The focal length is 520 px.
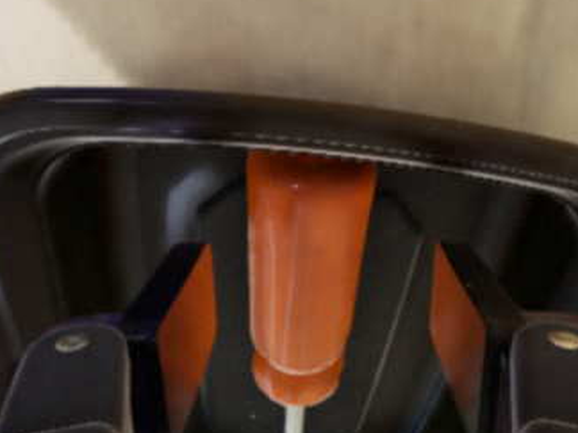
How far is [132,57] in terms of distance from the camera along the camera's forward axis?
0.125m

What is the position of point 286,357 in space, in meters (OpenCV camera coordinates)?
(0.000, 0.038, 0.141)

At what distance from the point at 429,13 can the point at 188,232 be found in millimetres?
88

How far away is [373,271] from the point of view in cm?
15.8

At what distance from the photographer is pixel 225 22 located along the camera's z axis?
0.388ft

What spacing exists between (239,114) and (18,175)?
49 millimetres

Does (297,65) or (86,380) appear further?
(297,65)

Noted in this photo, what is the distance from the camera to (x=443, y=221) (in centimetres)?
14.7

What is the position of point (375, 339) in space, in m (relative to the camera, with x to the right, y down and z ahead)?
(0.030, 0.042, 0.178)

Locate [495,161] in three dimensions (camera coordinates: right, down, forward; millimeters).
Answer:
(34, -9, 84)

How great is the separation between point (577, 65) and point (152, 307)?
0.108 metres

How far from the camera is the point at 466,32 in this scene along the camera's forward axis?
0.380 feet

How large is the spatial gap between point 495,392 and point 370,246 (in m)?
0.081

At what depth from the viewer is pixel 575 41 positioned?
0.115 m

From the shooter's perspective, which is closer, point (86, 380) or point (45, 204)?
point (86, 380)

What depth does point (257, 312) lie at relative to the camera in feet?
0.461

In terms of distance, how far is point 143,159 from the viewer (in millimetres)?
140

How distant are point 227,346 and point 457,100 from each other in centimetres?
11.3

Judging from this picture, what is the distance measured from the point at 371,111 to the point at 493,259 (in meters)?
0.090

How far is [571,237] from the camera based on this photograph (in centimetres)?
11.5
